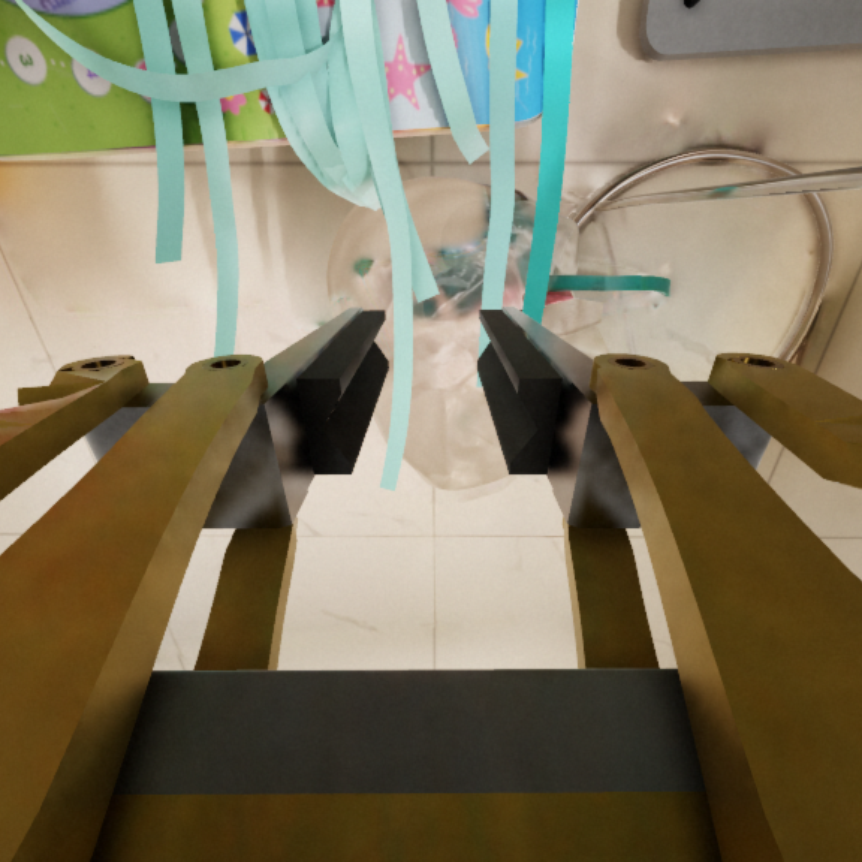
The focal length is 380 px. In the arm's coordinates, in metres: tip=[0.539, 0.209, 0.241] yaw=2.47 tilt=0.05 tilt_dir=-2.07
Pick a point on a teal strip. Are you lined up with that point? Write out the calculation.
Teal strip: at (557, 51)
Where the gripper would land: (437, 284)
Gap right in the image: about 0.071 m
Gap up in the image: about 0.133 m
Image right, in the arm's axes = (cos(yaw), sin(yaw)) = (cos(2.47), sin(2.47)) = (-0.783, 0.622)
Image up, in the arm's axes = (-sin(yaw), cos(yaw)) = (-0.622, -0.783)
Move = gap right * image right + gap up * image up = 0.071 * (-0.783, 0.622) + 0.133 * (-0.622, -0.783) = (-0.138, -0.060) m
Target = tip + move = (0.539, 0.209) + (-0.138, -0.060) = (0.401, 0.149) m
Length of the move = sqrt((-0.138)^2 + (-0.060)^2) = 0.150 m
Lined up (within 0.02 m)? 0.150 >= 0.02, so no
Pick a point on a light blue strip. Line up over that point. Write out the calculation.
Light blue strip: at (500, 133)
Where the gripper would land: (437, 284)
Gap right in the image: about 0.041 m
Gap up in the image: about 0.095 m
Image right, in the arm's axes = (cos(yaw), sin(yaw)) = (cos(2.47), sin(2.47)) = (-0.783, 0.622)
Image up, in the arm's axes = (-sin(yaw), cos(yaw)) = (-0.622, -0.783)
Move = gap right * image right + gap up * image up = 0.041 * (-0.783, 0.622) + 0.095 * (-0.622, -0.783) = (-0.091, -0.049) m
Target = tip + move = (0.539, 0.209) + (-0.091, -0.049) = (0.448, 0.160) m
Length of the move = sqrt((-0.091)^2 + (-0.049)^2) = 0.103 m
Lined up before the move (within 0.02 m)? 0.103 >= 0.02, so no
